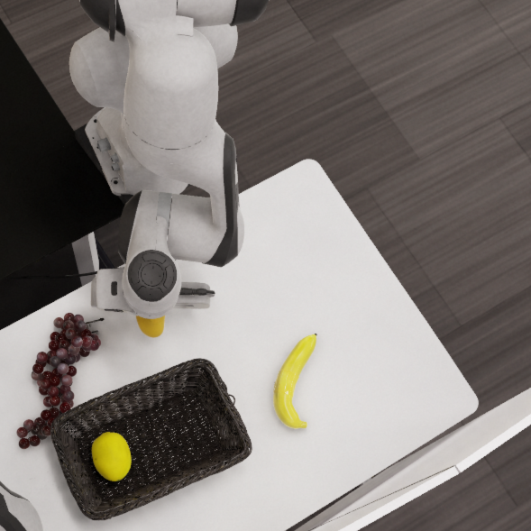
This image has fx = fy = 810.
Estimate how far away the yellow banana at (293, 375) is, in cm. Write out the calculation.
True size: about 15.3 cm
Edges: (288, 426), (297, 343)
Size in pixels = sqrt((297 - 288)^2 + (426 - 343)^2) = 83 px
Depth = focal length * true size / size in pixels = 810 * 15.3 / 83 = 149.3 cm
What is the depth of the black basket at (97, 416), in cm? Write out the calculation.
True size: about 30.4 cm
Edges: (64, 474), (235, 403)
Size in pixels = sqrt((235 - 64)^2 + (474 - 403)^2) = 185 px
Depth = focal length * true size / size in pixels = 810 * 30.4 / 185 = 133.1 cm
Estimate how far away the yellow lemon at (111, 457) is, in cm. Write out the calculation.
True size: about 8.1 cm
Edges: (111, 432), (111, 481)
Size in pixels = 481 - 432 = 49 px
Depth = focal length * true size / size in pixels = 810 * 8.1 / 49 = 133.9 cm
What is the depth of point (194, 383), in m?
1.414
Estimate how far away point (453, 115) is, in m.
2.492
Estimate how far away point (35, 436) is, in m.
1.394
